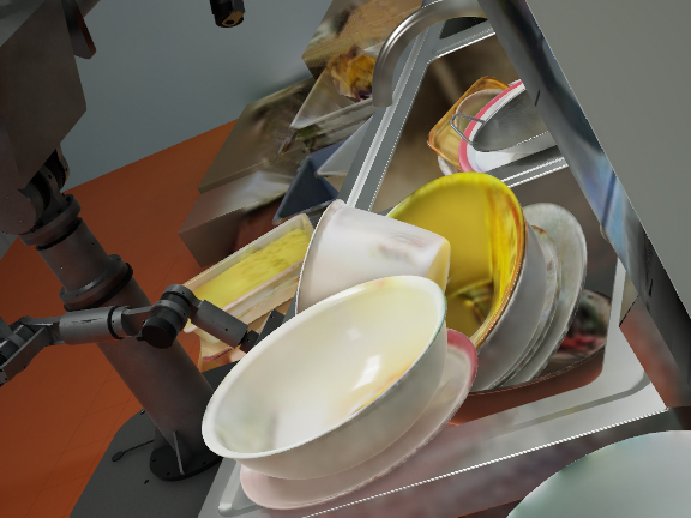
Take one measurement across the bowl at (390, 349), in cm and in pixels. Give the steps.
True size: about 26.9 cm
Opposite edges: (227, 457), (446, 311)
Size in the image = sqrt((446 - 227)^2 + (457 - 311)^2) = 263 px
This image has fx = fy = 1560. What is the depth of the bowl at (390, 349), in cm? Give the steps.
Distance from the camera = focal length * true size / size in the image = 1560 * 26.9 / 263 = 159.6 cm
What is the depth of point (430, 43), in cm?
265.0
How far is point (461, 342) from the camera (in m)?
1.71
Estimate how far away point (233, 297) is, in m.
3.88
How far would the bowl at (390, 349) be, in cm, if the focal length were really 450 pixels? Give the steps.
Distance from the camera = focal length * true size / size in the image = 450 * 26.9 / 263 = 46.0 cm
